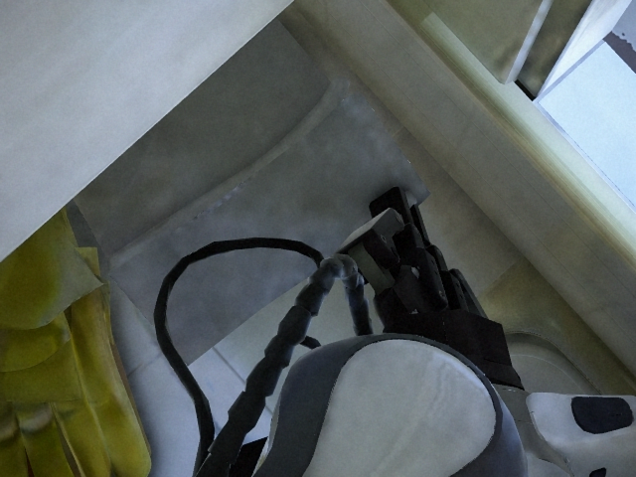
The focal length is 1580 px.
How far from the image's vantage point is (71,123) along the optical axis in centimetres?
54.8

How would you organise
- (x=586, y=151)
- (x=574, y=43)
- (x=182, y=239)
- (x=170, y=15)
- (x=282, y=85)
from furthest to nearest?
(x=282, y=85)
(x=182, y=239)
(x=586, y=151)
(x=574, y=43)
(x=170, y=15)

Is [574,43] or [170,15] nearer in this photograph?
[170,15]

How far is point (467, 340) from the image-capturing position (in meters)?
0.766

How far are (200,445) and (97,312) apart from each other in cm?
38.8

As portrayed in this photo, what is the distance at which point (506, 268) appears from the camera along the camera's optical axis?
981 millimetres

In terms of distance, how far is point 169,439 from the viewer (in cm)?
98.1

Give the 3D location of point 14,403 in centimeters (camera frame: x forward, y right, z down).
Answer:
(94.9, -18.3, 9.9)

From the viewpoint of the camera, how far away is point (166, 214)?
956 millimetres

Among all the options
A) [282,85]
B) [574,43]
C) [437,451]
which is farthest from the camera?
[282,85]

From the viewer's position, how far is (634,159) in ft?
2.332

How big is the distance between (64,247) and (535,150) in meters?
0.346

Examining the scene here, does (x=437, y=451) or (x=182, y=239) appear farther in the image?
(x=182, y=239)

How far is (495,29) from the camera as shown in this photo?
2.091ft

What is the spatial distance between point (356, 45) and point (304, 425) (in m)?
0.384

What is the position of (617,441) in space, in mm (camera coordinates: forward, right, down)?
(737, 140, 95)

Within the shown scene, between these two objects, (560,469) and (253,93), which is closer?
(560,469)

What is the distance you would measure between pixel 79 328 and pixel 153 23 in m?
0.455

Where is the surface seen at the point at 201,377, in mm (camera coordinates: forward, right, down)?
(984, -73, 86)

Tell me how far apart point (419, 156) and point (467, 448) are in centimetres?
43.2

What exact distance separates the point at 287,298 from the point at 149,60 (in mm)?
443

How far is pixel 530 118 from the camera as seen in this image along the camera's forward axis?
71.3 cm

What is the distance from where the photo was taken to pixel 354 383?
58.4cm
